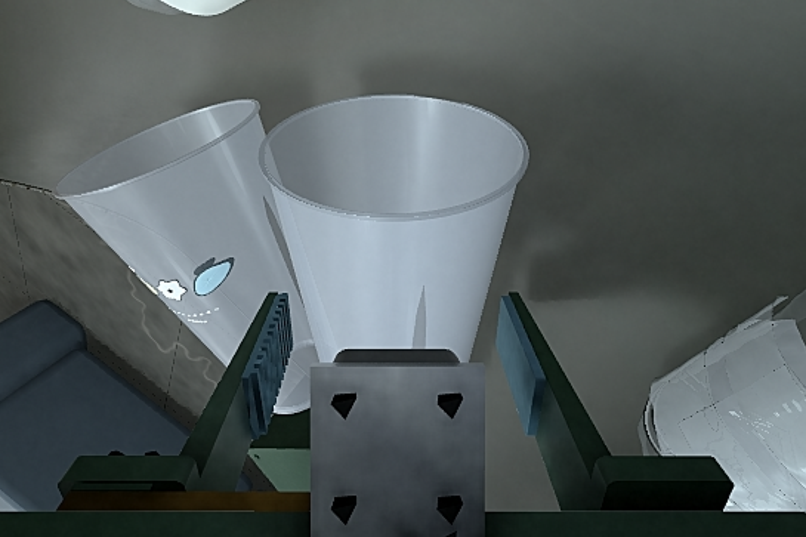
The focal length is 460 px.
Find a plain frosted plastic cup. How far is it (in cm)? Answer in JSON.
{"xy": [419, 187], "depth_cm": 19.3}
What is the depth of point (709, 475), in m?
0.095
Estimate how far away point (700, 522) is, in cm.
8.4
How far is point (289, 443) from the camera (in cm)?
76.6
